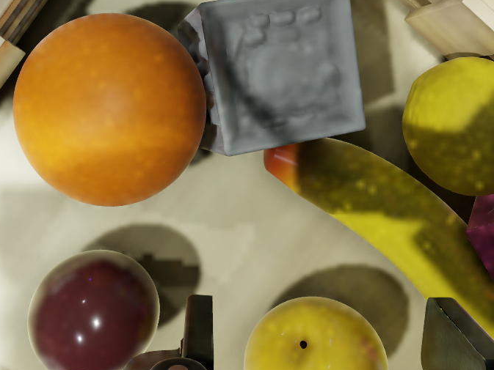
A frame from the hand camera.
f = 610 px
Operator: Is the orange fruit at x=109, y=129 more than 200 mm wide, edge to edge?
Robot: no
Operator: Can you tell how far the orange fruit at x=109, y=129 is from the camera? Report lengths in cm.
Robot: approx. 19.8 cm
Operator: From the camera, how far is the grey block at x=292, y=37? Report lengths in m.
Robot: approx. 0.219 m
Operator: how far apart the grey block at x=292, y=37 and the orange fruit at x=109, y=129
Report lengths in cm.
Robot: approx. 7.5 cm
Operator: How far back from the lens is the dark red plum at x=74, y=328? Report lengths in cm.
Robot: approx. 22.5 cm
